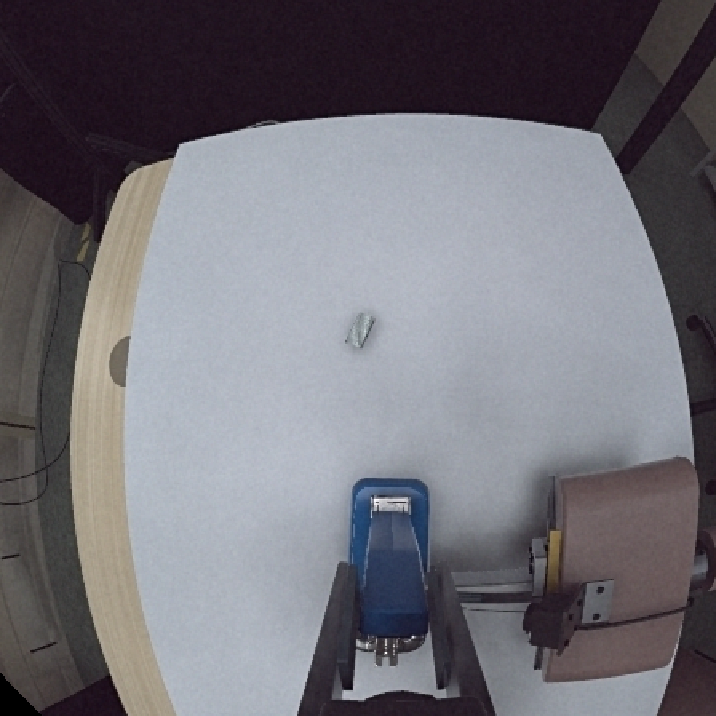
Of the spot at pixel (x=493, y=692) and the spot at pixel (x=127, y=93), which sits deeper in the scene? the spot at pixel (x=127, y=93)
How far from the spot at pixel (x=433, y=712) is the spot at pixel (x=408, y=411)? 21.2 centimeters
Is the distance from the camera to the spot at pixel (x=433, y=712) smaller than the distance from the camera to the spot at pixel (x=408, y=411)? yes
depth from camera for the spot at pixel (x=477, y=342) 24.8 centimeters
